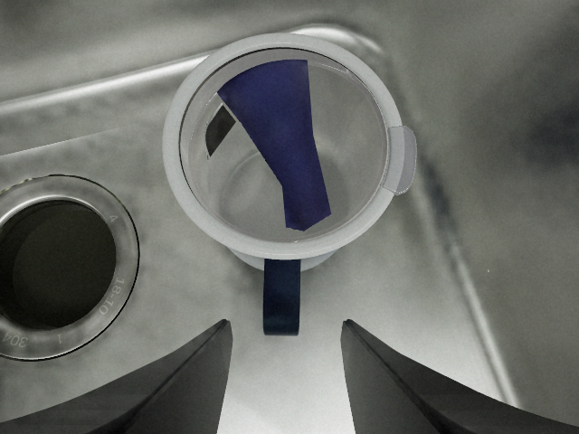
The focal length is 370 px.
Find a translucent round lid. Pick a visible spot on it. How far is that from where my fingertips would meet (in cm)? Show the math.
Where the fingertips would meet: at (286, 328), depth ~ 12.2 cm
Translucent round lid: at (282, 117), depth ~ 14.5 cm
Ahead = object depth - fingertip depth = 14.5 - 12.2 = 2.3 cm
Right of the fingertips ~ -0.2 cm
Down from the fingertips ~ -7.7 cm
Total distance = sqrt(ahead**2 + right**2 + down**2) = sqrt(2.3**2 + (-0.2)**2 + (-7.7)**2) = 8.0 cm
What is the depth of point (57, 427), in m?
0.044
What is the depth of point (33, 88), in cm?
23.8
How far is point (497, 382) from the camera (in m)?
0.214
